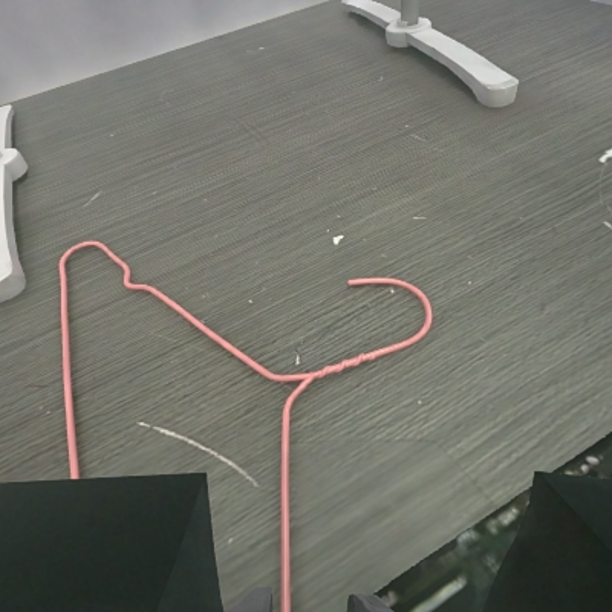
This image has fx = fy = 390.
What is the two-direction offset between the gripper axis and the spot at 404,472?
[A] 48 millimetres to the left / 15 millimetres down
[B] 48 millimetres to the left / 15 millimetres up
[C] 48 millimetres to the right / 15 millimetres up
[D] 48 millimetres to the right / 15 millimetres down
[D] 48 millimetres to the right / 15 millimetres down
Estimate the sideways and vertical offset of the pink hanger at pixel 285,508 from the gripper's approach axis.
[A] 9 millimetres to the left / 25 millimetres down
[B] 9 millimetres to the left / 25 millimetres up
[A] 9 millimetres to the left / 25 millimetres down
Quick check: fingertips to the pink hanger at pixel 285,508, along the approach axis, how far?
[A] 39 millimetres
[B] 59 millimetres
[B] 59 millimetres
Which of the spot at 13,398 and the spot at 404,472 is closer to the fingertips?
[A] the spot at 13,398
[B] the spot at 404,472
[B] the spot at 404,472
